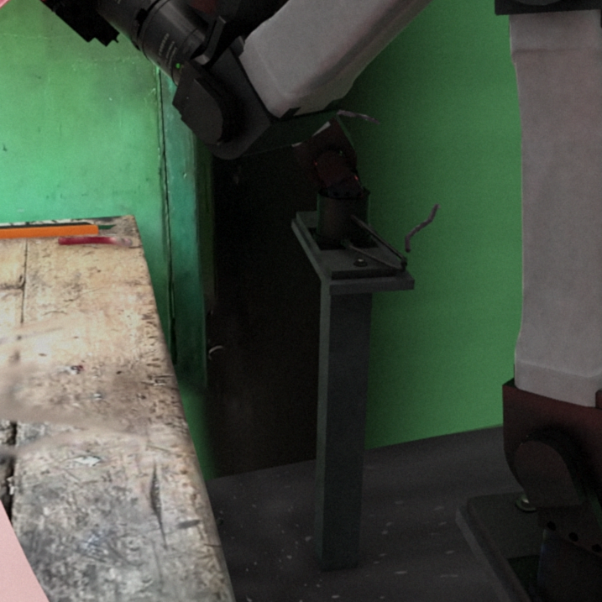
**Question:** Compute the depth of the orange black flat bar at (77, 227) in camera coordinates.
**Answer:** about 1103 millimeters

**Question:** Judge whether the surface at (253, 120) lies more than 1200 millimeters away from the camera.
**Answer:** no

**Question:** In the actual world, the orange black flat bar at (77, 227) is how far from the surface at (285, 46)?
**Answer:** about 627 millimeters

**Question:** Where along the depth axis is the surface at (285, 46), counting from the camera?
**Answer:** about 537 millimeters

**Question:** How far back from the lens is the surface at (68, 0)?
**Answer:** about 632 millimeters

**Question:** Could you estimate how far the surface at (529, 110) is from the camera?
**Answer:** about 438 millimeters

